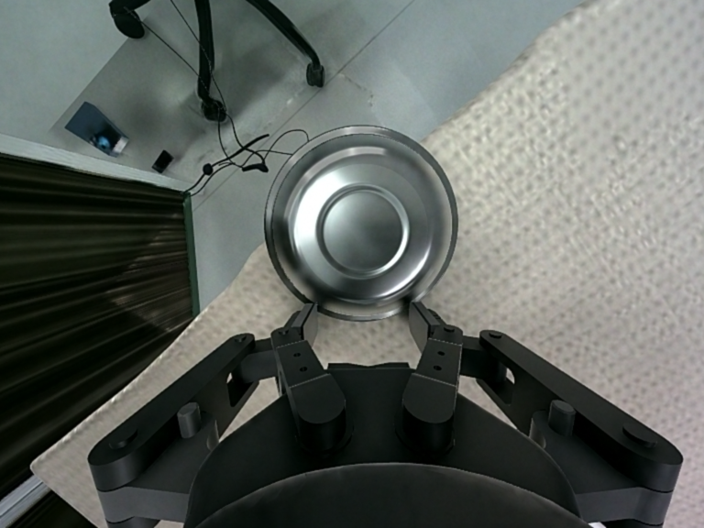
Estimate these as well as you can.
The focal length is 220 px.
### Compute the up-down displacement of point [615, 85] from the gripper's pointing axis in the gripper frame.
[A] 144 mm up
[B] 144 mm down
[A] 144 mm up

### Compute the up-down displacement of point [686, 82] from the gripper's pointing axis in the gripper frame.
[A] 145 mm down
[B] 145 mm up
[B] 145 mm up

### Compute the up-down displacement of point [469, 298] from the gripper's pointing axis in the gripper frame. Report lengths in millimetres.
11 mm up.

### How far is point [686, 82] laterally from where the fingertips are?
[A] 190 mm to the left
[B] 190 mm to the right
[B] 190 mm to the right

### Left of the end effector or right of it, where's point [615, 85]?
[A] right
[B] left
[A] right

